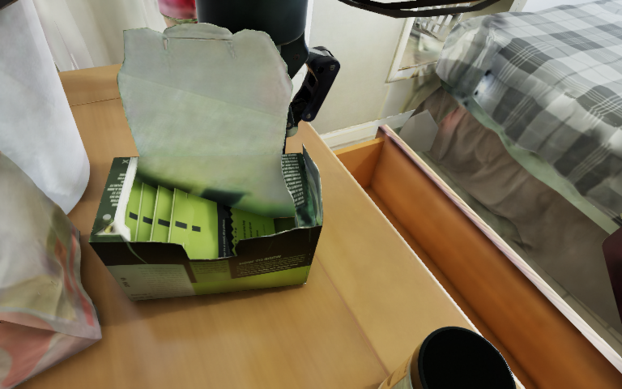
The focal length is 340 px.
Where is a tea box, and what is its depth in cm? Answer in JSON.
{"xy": [210, 93], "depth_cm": 20.4}
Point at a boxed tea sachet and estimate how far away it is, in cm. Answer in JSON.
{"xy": [150, 203], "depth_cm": 24.6}
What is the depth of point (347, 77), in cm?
150.1
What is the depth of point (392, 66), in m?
1.572
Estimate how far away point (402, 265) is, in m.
0.298
